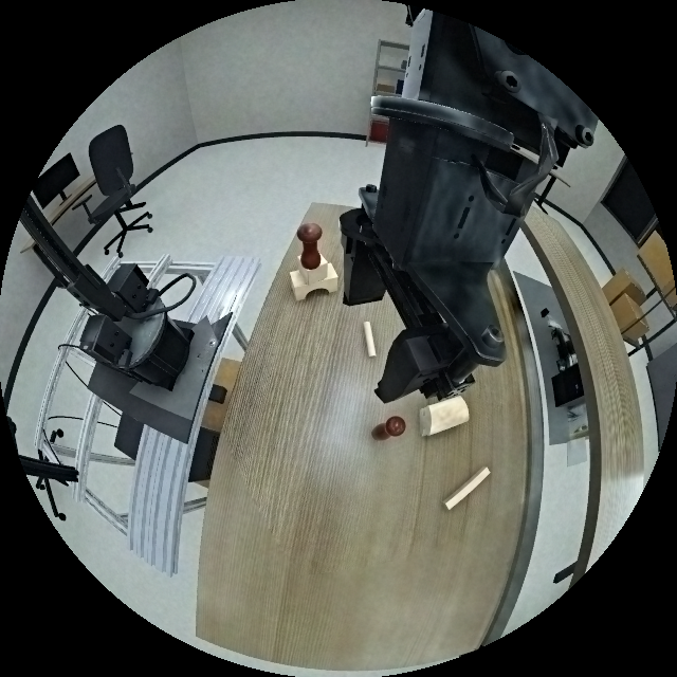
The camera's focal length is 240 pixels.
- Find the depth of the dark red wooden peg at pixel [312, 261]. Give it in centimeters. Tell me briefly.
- I'd say 26.1 cm.
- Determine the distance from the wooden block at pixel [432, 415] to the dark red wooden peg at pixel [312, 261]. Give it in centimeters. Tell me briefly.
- The distance is about 21.5 cm.
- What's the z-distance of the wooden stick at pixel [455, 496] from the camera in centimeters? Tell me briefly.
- 19.8 cm.
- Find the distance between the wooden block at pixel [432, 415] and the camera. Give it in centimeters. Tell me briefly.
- It's about 22.4 cm away.
